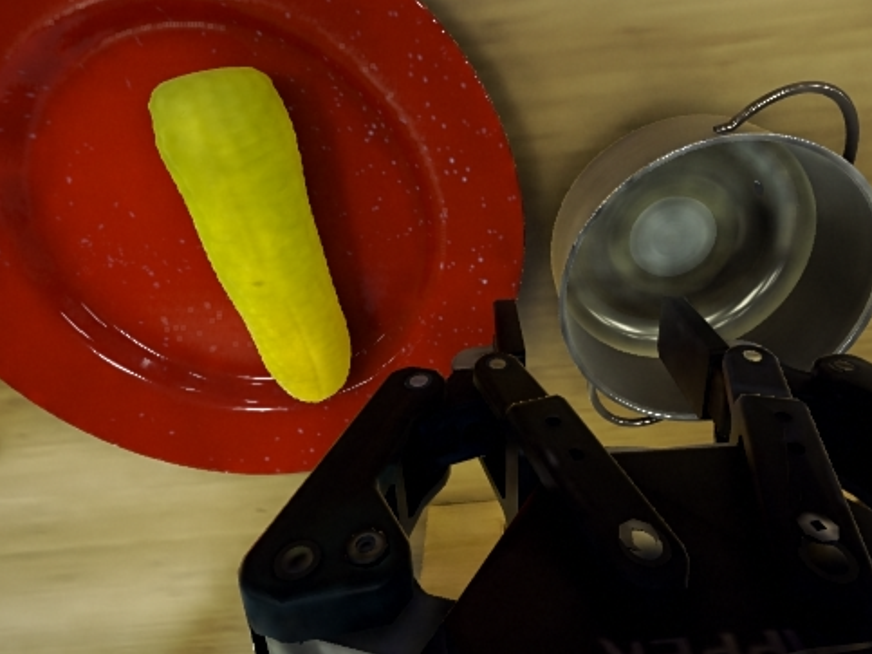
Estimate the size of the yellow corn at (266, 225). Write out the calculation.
Physical size ≈ 14.0 cm
Edge pixels: (195, 72), (342, 386)
Apparent size = √((342 − 195)² + (386 − 72)²) = 347 px
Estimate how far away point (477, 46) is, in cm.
20.5
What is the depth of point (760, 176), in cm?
23.0
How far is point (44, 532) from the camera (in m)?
0.32
